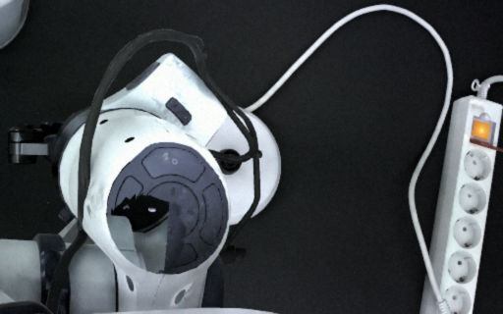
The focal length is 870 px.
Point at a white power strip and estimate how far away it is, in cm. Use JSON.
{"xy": [475, 139], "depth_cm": 105.1}
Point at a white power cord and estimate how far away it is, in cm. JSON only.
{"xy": [437, 129], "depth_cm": 107.5}
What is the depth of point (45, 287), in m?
0.484
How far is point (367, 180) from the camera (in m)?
1.042
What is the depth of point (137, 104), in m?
0.596
